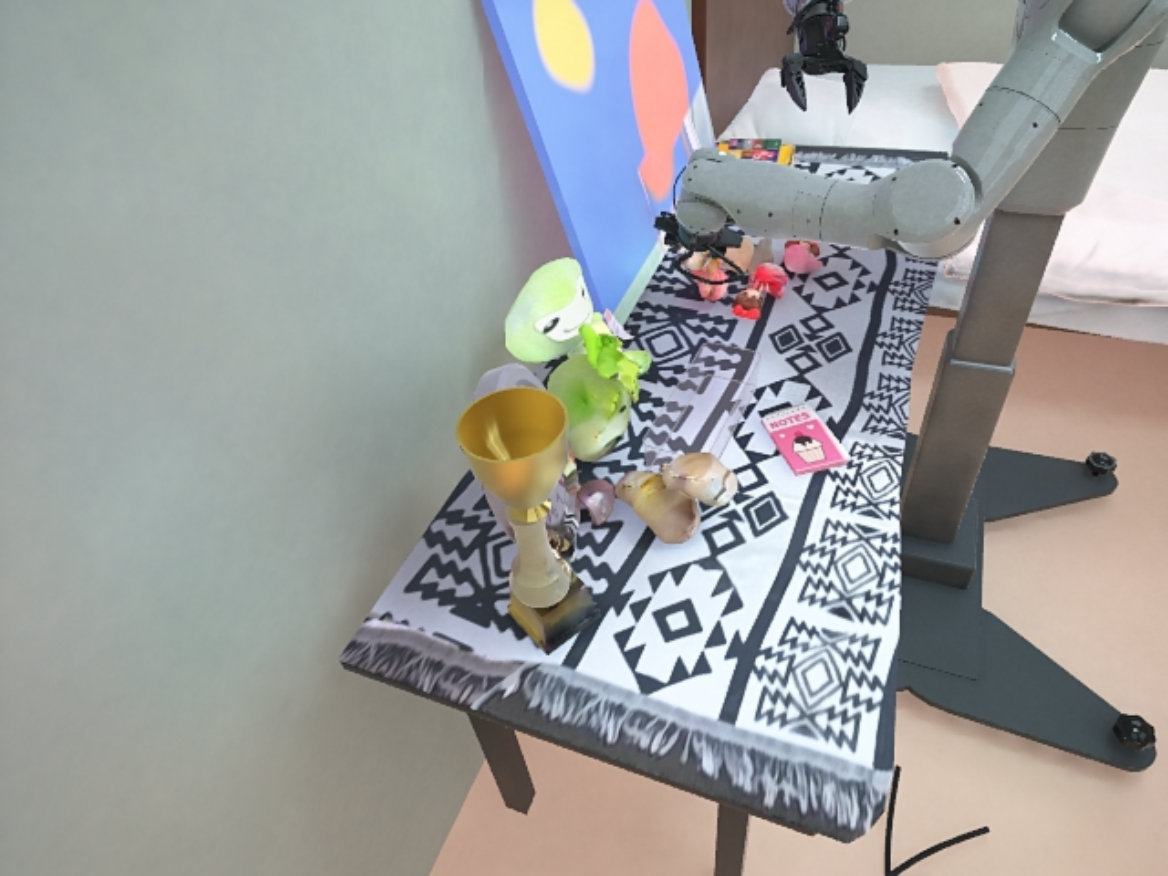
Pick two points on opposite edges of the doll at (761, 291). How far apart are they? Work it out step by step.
True size ≈ 11.5 cm
Opposite edges: (743, 317), (780, 266)
Size in the image = √((780 − 743)² + (317 − 266)²) = 63 px
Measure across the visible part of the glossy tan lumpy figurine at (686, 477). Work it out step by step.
True size ≈ 12.3 cm
Opposite edges: (644, 520), (711, 453)
Size in the image = √((711 − 644)² + (520 − 453)²) = 95 px
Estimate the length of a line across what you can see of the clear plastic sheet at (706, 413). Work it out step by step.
True size ≈ 10.7 cm
Opposite edges: (672, 392), (733, 430)
Size in the image = √((733 − 672)² + (430 − 392)²) = 72 px
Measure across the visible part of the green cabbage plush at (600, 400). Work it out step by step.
True size ≈ 13.7 cm
Opposite edges: (553, 371), (629, 418)
Size in the image = √((629 − 553)² + (418 − 371)²) = 89 px
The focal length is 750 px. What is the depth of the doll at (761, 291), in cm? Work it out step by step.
Depth = focal length × true size / size in the image = 750 × 11.5 / 63 = 136.9 cm
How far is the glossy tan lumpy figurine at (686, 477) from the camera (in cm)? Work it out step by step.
Depth = focal length × true size / size in the image = 750 × 12.3 / 95 = 97.1 cm
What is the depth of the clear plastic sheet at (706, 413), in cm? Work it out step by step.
Depth = focal length × true size / size in the image = 750 × 10.7 / 72 = 111.5 cm
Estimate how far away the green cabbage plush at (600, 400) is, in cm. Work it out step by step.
Depth = focal length × true size / size in the image = 750 × 13.7 / 89 = 115.4 cm
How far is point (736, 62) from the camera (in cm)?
232.1
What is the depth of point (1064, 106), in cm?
84.4
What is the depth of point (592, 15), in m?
1.259
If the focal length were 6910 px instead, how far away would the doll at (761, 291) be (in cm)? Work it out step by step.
Depth = focal length × true size / size in the image = 6910 × 11.5 / 63 = 1261.3 cm
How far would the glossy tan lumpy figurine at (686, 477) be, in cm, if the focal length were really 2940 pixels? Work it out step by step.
Depth = focal length × true size / size in the image = 2940 × 12.3 / 95 = 380.7 cm
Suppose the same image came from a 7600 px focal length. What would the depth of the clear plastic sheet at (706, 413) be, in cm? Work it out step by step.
Depth = focal length × true size / size in the image = 7600 × 10.7 / 72 = 1129.4 cm
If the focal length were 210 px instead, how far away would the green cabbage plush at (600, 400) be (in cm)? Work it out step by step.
Depth = focal length × true size / size in the image = 210 × 13.7 / 89 = 32.3 cm
